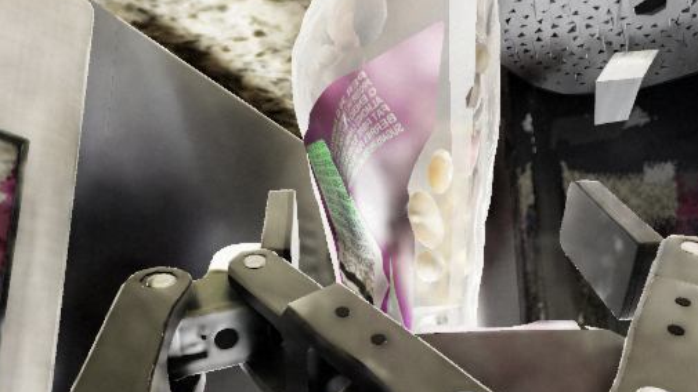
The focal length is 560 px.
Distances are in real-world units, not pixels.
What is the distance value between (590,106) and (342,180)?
13.0cm

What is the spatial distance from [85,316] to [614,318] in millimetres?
206

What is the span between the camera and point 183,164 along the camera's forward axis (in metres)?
0.235

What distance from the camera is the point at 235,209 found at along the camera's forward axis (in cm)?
26.2

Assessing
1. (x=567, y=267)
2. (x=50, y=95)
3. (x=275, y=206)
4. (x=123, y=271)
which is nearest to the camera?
(x=275, y=206)

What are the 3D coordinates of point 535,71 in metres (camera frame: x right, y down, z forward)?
(0.080, -0.053, 0.247)

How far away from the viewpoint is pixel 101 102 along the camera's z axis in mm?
202

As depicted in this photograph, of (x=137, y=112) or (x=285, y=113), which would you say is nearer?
(x=137, y=112)

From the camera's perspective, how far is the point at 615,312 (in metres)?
0.138

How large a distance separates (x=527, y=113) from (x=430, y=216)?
0.280 feet

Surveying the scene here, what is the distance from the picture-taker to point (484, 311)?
9.43 inches

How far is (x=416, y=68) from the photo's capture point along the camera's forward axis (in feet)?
0.637

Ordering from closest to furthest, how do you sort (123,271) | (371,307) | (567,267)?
(371,307)
(123,271)
(567,267)

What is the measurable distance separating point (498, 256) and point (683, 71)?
0.115 metres

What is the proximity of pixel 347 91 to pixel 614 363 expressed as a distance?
133 millimetres

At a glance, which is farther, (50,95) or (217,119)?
(217,119)

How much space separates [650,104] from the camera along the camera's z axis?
0.265m

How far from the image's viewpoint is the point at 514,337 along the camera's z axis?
0.321 feet

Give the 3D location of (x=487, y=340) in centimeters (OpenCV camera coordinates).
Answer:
(2.4, 2.5, 9.7)

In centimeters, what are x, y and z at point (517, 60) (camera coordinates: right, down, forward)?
(6.9, -5.6, 23.8)

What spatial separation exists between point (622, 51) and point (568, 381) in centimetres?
18.8

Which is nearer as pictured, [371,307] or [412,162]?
[371,307]

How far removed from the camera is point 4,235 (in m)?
0.159
